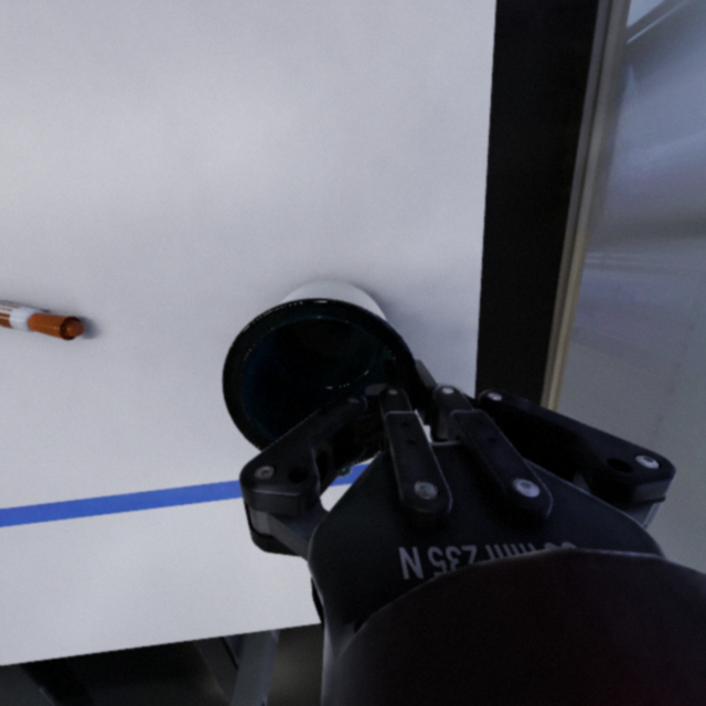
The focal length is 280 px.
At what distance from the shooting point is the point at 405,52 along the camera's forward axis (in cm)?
17.3

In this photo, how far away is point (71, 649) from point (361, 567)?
1.940 feet

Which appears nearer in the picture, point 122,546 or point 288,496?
point 288,496

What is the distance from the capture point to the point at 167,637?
0.369 meters

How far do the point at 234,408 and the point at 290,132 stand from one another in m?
0.179

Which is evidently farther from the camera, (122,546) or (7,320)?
(122,546)

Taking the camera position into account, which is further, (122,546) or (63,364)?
(122,546)

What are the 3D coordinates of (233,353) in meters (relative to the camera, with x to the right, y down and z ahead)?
(-0.059, 0.000, 0.139)

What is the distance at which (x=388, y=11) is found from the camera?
166 millimetres

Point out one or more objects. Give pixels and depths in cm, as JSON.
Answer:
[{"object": "marker", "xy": [8, 319], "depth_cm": 19.8}]

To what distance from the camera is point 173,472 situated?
0.904 ft

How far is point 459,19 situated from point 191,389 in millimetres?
321

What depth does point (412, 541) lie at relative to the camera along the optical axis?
65 millimetres

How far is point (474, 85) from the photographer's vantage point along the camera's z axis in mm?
180

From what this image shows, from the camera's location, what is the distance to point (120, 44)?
0.164 metres

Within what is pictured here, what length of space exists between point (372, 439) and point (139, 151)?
233mm

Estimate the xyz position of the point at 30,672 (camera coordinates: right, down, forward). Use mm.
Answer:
(-870, 862, 755)

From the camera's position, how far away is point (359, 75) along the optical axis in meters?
0.175
